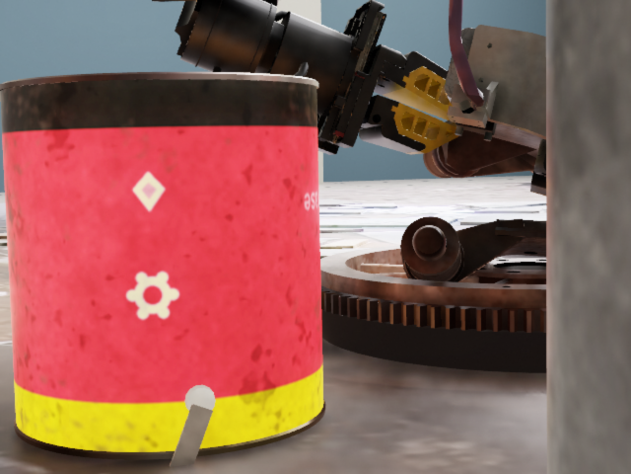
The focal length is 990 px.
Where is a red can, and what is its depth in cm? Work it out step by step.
Location: (200, 359)
Edge pixels: (158, 72), (167, 459)
Span in the image = √((167 − 158)² + (459 − 72)²) = 387 px
Physical span ≈ 16.1 cm
Depth = focal length × physical span / span in the image = 990 × 16.1 / 387 = 41.2 cm
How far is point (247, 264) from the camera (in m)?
0.424
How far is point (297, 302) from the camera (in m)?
0.447
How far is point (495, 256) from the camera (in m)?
0.618
